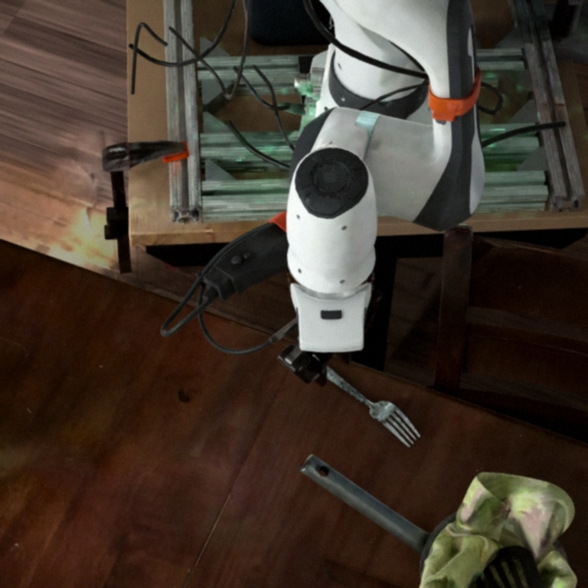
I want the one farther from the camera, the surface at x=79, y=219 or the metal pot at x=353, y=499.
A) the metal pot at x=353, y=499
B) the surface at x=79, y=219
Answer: B) the surface at x=79, y=219
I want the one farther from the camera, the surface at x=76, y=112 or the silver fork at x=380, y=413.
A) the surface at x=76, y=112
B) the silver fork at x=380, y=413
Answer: A) the surface at x=76, y=112
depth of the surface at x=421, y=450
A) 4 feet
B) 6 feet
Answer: B) 6 feet
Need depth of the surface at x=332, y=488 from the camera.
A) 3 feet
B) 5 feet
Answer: B) 5 feet
